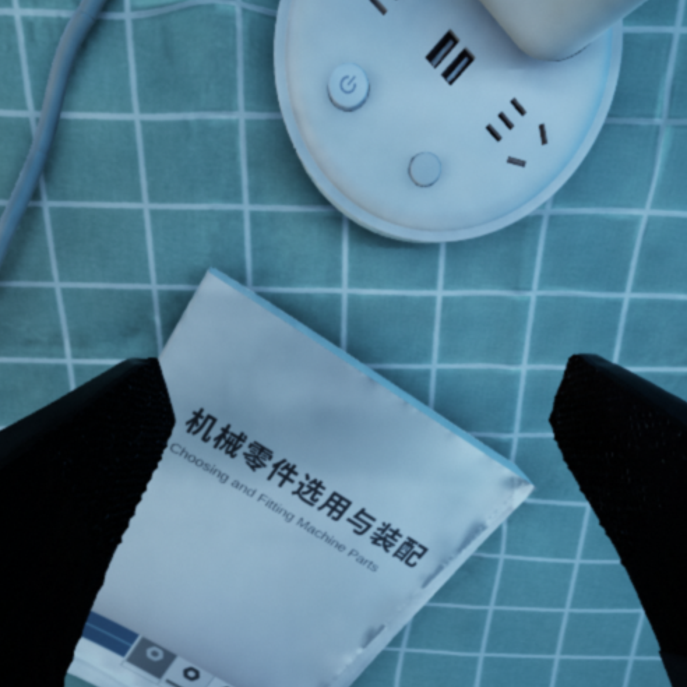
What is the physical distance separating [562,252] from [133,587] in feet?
0.952

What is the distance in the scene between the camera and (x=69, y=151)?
194 mm

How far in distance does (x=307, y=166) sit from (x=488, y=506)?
7.13 inches

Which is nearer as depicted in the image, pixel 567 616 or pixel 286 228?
pixel 286 228

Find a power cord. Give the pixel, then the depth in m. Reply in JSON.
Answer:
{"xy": [84, 24], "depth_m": 0.176}

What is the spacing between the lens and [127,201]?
0.200 metres

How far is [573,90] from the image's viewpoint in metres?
0.158

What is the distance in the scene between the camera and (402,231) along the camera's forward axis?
17.5 centimetres

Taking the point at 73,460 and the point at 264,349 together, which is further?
the point at 264,349

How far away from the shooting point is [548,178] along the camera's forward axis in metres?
0.167

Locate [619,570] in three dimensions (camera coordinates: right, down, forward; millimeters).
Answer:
(166, 136, 247)

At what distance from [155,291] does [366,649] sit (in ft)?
0.758

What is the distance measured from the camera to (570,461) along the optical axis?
0.320ft

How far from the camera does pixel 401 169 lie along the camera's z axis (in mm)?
166

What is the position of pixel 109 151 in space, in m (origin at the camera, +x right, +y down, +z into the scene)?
(-0.108, -0.089, 0.194)

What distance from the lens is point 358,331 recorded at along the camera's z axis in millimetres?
213

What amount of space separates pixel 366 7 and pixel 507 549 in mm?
275

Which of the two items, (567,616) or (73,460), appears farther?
(567,616)
